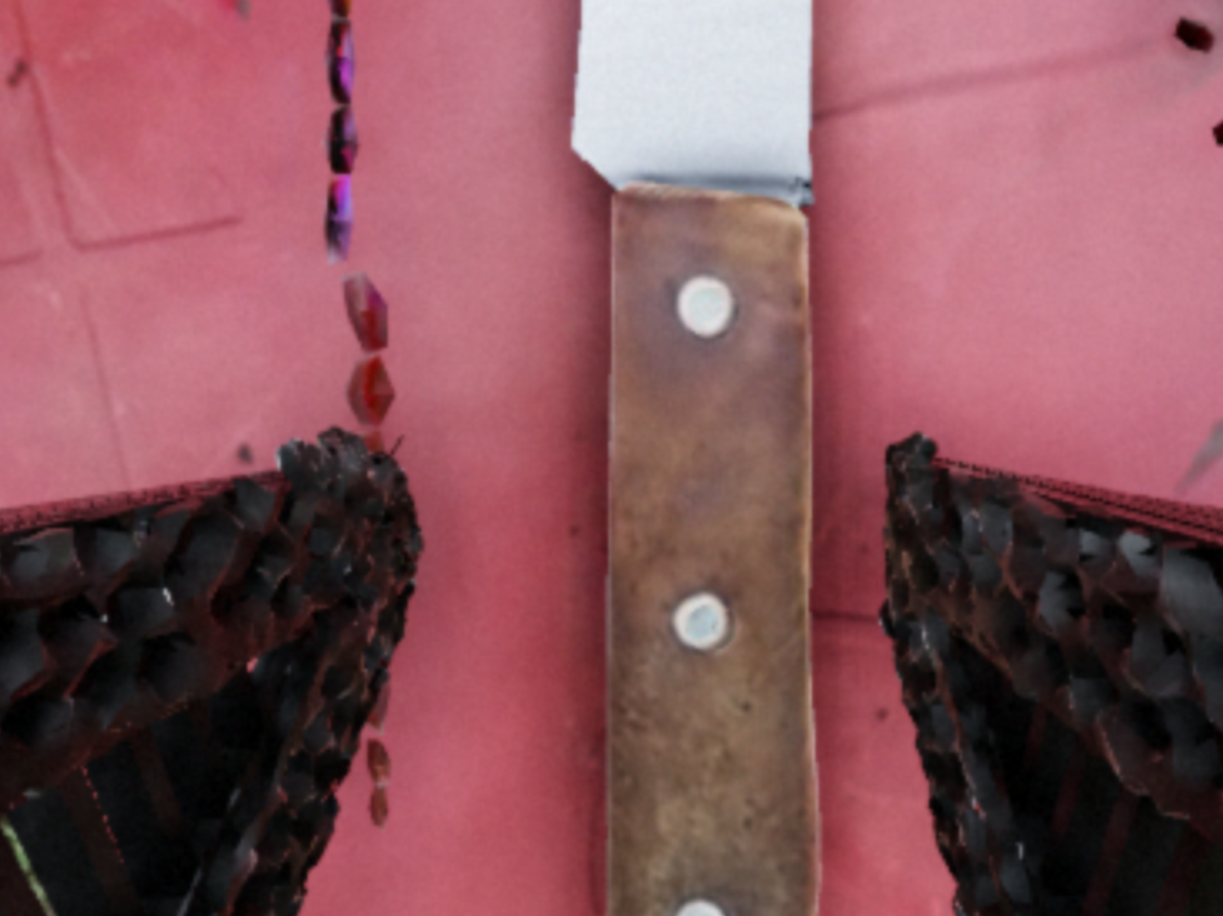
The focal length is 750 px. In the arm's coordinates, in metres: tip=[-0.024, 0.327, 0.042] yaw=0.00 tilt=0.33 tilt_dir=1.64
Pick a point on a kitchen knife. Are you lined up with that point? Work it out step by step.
Kitchen knife: at (720, 483)
Where the gripper would land: (649, 498)
Offset right in the picture: about 0.008 m
Offset up in the picture: about 0.002 m
Picture right, in the arm's axes = (cos(yaw), sin(yaw)) = (cos(0.00), sin(0.00)) = (1.000, 0.000)
Picture up, in the arm's axes = (-sin(yaw), cos(yaw)) = (0.000, 1.000)
Move = offset right * picture right + offset up * picture up = 0.008 * (1.000, 0.000) + 0.002 * (0.000, 1.000) = (0.008, 0.002) m
New position = tip + move = (-0.024, 0.327) + (0.008, 0.002) = (-0.016, 0.329) m
Distance to move = sqrt(0.008^2 + 0.002^2) = 0.008 m
Lined up (within 0.02 m)? 0.008 < 0.02, so yes
